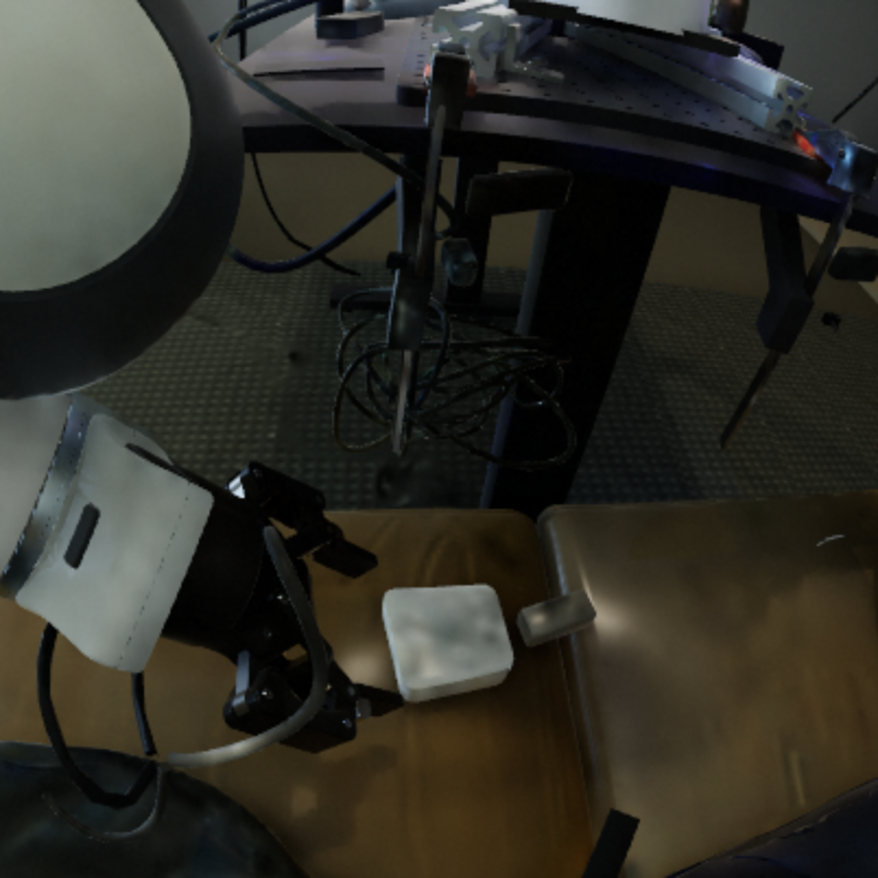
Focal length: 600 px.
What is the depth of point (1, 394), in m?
0.107
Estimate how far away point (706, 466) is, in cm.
114.9
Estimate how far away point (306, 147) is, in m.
0.279
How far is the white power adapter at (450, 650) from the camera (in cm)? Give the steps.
True size: about 7.0 cm
Edges: (437, 587), (459, 692)
Apparent size = sqrt((459 - 437)^2 + (692 - 587)^2) = 107 px
Depth = focal length * true size / apparent size = 600 * 7.0 / 107 = 39.3 cm
